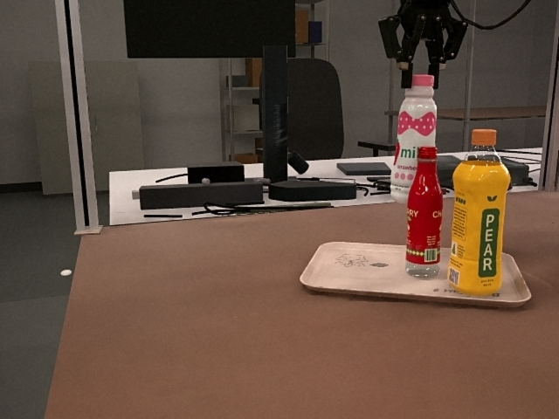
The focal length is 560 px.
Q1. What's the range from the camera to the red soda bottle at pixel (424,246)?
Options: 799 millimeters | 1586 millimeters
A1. 799 millimeters

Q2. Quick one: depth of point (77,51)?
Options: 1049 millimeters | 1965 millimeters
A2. 1049 millimeters

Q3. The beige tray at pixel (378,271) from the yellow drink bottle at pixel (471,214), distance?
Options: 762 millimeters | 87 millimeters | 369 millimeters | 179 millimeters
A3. 179 millimeters

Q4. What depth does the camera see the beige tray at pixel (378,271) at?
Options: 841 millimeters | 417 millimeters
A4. 841 millimeters

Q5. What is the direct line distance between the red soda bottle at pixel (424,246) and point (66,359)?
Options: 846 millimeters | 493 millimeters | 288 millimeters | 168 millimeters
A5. 493 millimeters

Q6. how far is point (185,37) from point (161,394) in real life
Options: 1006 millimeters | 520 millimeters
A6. 1006 millimeters

